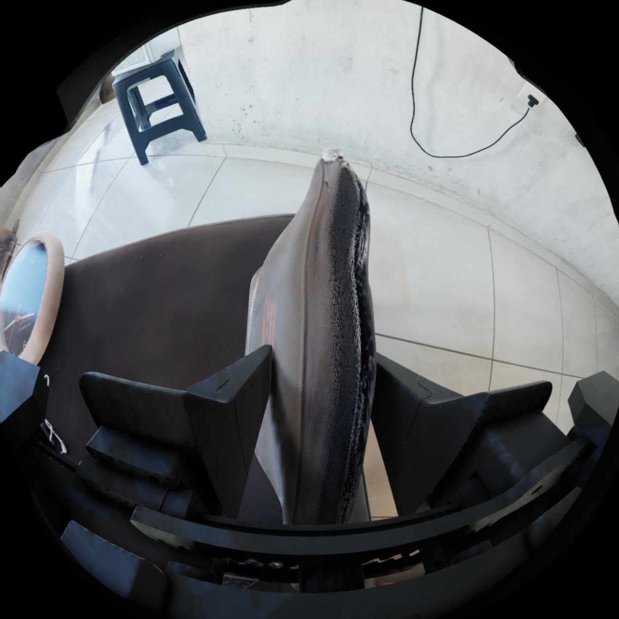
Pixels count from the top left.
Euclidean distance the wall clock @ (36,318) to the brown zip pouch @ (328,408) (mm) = 397
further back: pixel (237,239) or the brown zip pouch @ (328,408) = pixel (237,239)
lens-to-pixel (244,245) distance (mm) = 270
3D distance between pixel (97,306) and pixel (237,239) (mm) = 214
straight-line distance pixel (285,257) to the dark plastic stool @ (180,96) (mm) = 1152
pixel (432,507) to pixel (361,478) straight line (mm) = 221
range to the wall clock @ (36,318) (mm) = 185
